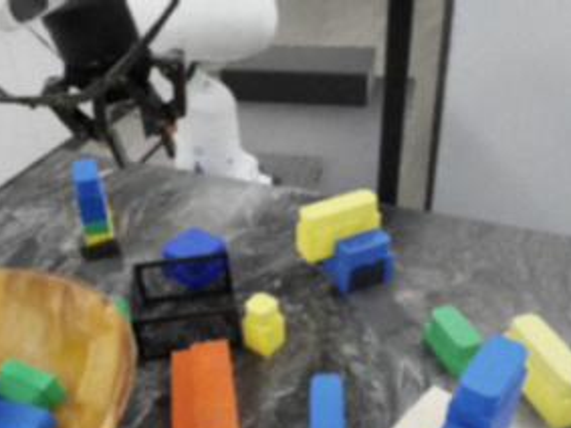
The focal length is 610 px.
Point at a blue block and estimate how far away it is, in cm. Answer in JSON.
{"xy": [91, 184], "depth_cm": 73.3}
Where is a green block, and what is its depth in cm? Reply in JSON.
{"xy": [45, 396], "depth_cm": 58.6}
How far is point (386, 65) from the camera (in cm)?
82.6
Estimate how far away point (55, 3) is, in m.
0.47
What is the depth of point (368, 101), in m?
1.55
